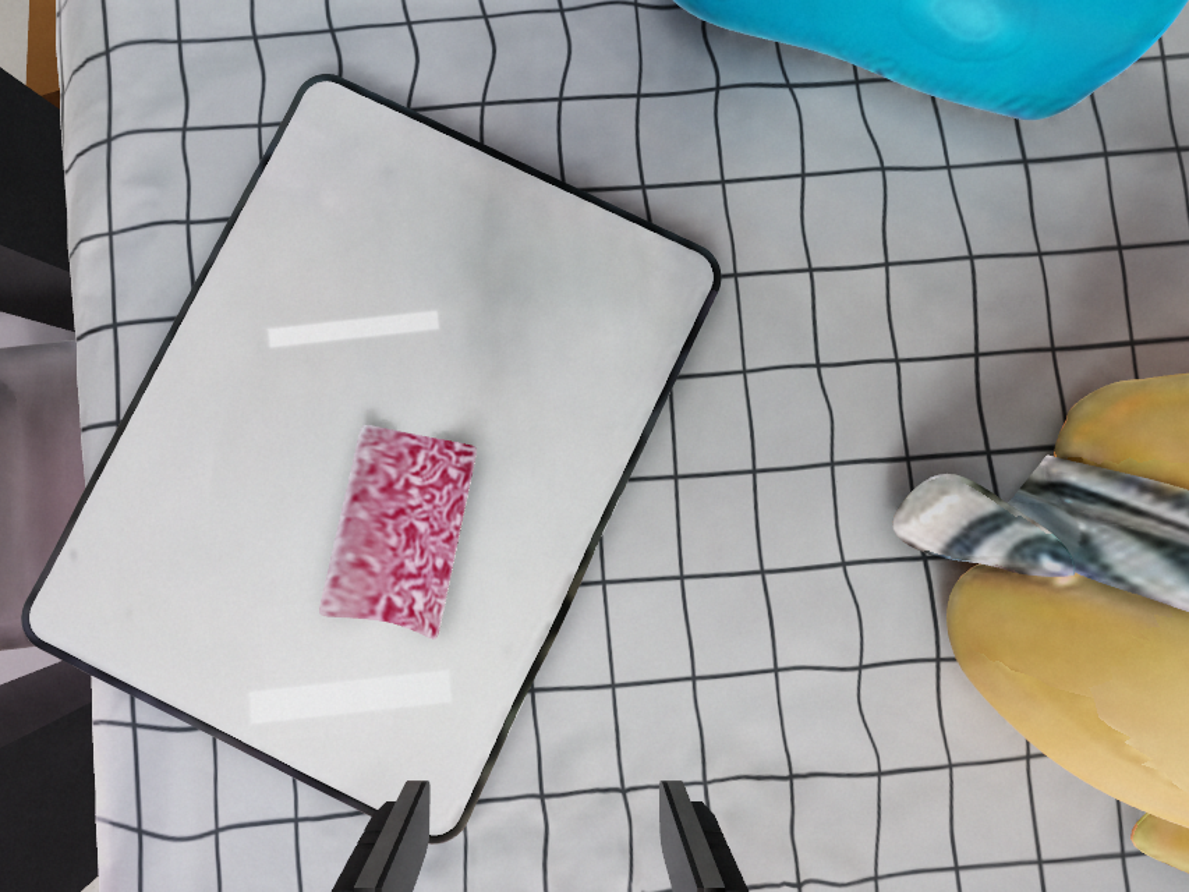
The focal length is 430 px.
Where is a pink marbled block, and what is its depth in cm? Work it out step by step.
Position in the image: (385, 538)
Edge pixels: (379, 621), (418, 435)
Span in the image = √((418 − 379)² + (621 − 435)²) = 190 px
Real span ≈ 8.7 cm
Distance = focal length × real span / span in the image = 430 × 8.7 / 190 = 19.7 cm
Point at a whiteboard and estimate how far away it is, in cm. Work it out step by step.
Position in the image: (163, 594)
Edge pixels: (230, 745), (511, 157)
Span in the image = √((511 − 230)² + (745 − 157)²) = 652 px
Real span ≈ 30.2 cm
Distance = focal length × real span / span in the image = 430 × 30.2 / 652 = 19.9 cm
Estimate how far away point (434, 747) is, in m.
0.192
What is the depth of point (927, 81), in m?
0.194
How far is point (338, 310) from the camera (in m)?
0.202
